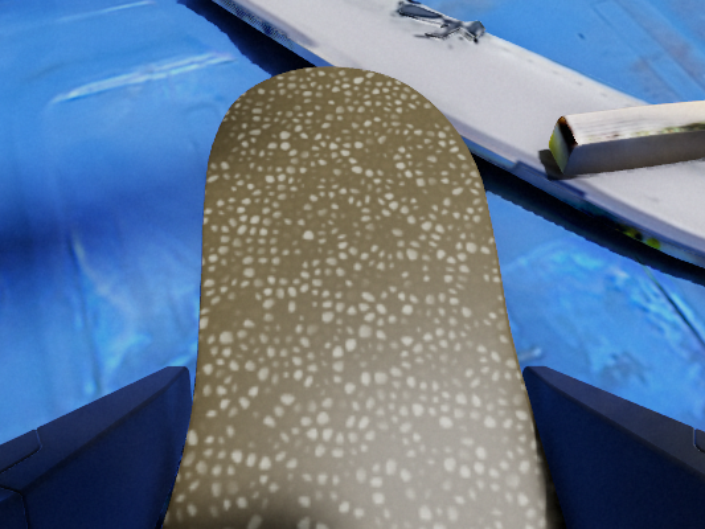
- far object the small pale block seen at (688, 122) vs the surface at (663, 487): the small pale block seen at (688, 122)
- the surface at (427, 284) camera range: 115 millimetres
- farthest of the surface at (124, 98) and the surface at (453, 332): the surface at (124, 98)
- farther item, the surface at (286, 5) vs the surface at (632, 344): the surface at (286, 5)
